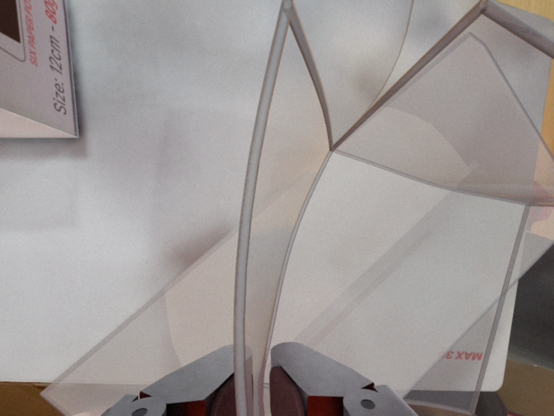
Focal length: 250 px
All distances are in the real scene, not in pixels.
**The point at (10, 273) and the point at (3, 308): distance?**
0.030 m

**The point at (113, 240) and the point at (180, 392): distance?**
0.170 m

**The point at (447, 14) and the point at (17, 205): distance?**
0.462 m

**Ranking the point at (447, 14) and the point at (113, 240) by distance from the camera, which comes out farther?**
the point at (447, 14)

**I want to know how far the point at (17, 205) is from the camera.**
0.211 m

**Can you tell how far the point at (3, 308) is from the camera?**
0.211 m

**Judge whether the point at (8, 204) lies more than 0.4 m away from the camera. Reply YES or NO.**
NO

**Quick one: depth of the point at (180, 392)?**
0.102 m

